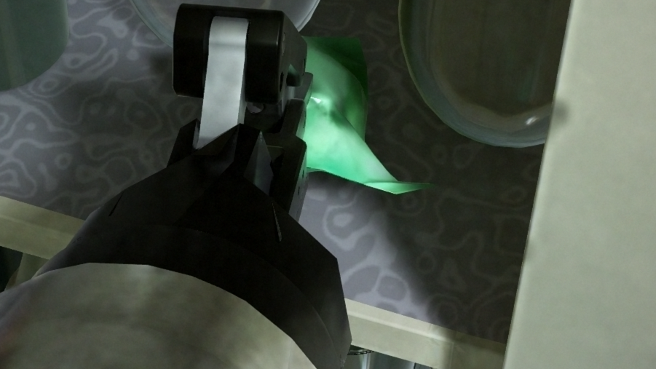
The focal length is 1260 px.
Find the distance between the spot at (526,269) and the camera.
The spot at (526,269) sits about 348 millimeters away.
Camera distance of the spot at (414,186)?
413 millimeters or so.
Please give distance of the spot at (414,186) from the spot at (526,269).
Roughly 74 millimeters in a straight line.
farther from camera: the spot at (617,118) or the spot at (603,306)?
The spot at (603,306) sits farther back.
Tell me: the spot at (101,240) or the spot at (33,327), which is nearer the camera?
The spot at (33,327) sits closer.
Distance from camera to the spot at (119,103): does it exceed 800 millimeters? (yes/no)
No.
Find the distance between the spot at (119,103) and the spot at (617,118).
Around 253 millimeters, point to point.
